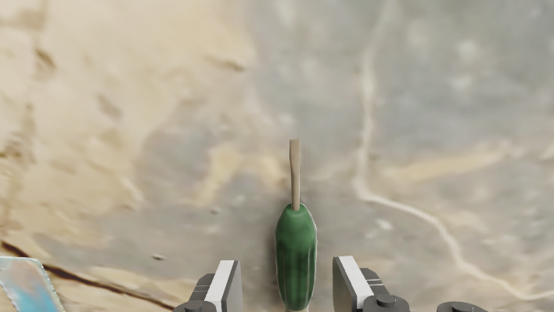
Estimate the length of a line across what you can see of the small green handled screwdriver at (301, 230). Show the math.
Physical span ~ 1.5 cm
Endpoints: (274, 230), (316, 230)
Apparent span = 316 - 274 = 42 px
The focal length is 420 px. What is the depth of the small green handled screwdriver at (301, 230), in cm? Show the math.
Depth = focal length * physical span / apparent span = 420 * 1.5 / 42 = 15.0 cm
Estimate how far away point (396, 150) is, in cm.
14.0
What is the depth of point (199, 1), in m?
0.108
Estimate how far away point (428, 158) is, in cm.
14.2
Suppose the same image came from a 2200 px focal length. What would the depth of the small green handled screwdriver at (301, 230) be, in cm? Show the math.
Depth = focal length * physical span / apparent span = 2200 * 1.5 / 42 = 78.6 cm
